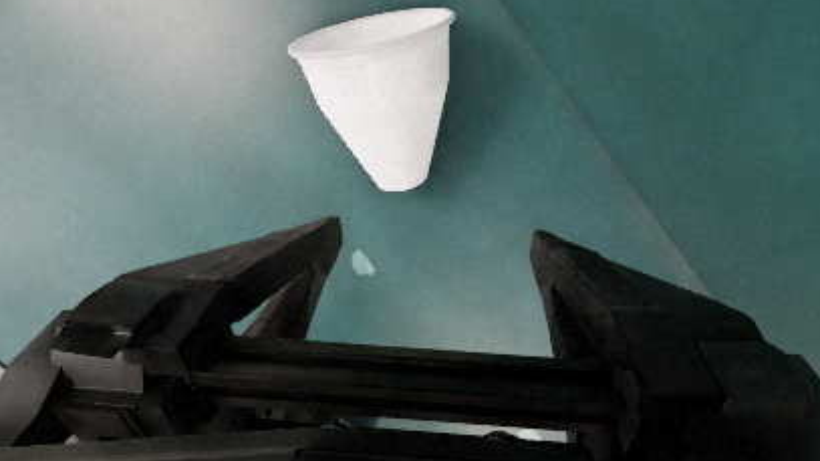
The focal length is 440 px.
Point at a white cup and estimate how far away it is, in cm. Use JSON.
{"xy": [397, 105], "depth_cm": 20.0}
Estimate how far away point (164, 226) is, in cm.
30.8
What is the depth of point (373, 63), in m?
0.185
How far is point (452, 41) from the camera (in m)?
0.243
